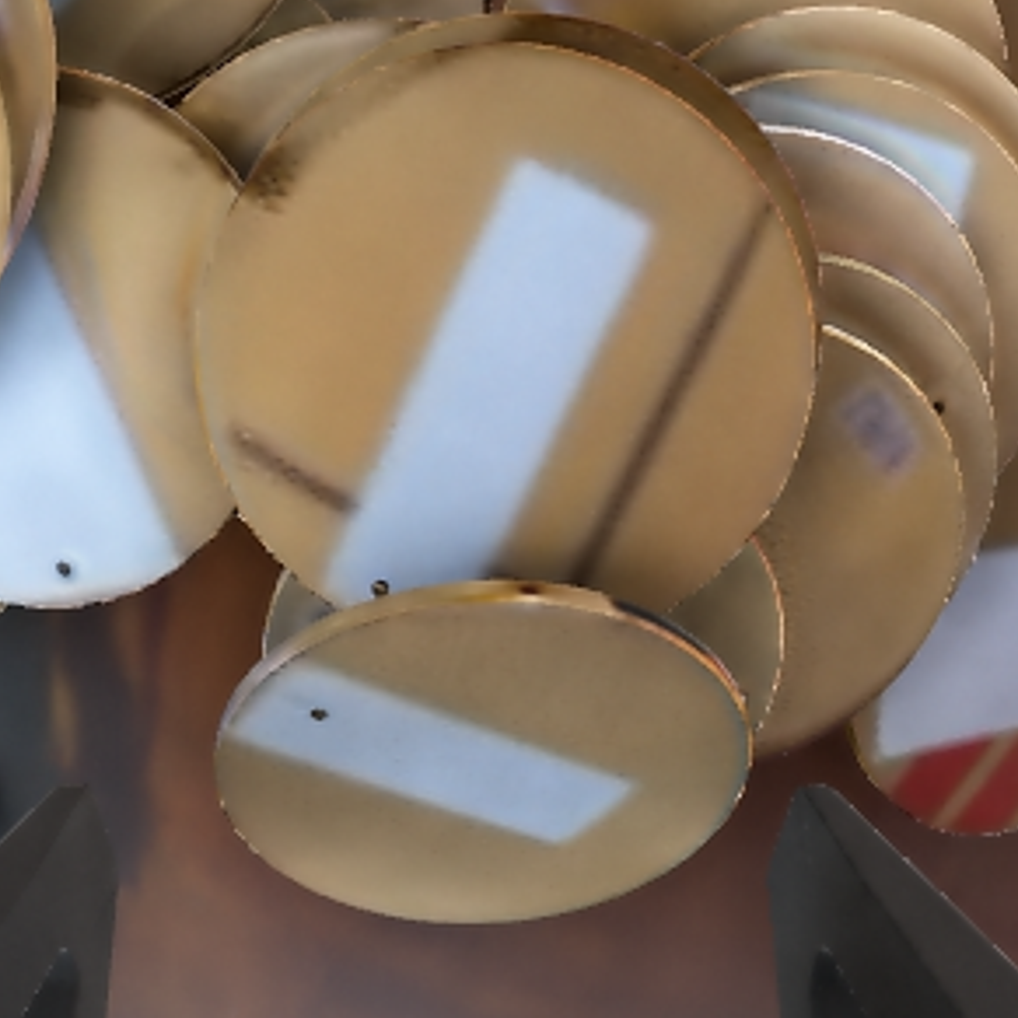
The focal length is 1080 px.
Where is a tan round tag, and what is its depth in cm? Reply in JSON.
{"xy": [383, 718], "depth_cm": 9.3}
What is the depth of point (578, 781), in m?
0.10
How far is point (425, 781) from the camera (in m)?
0.10
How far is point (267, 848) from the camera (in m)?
0.11
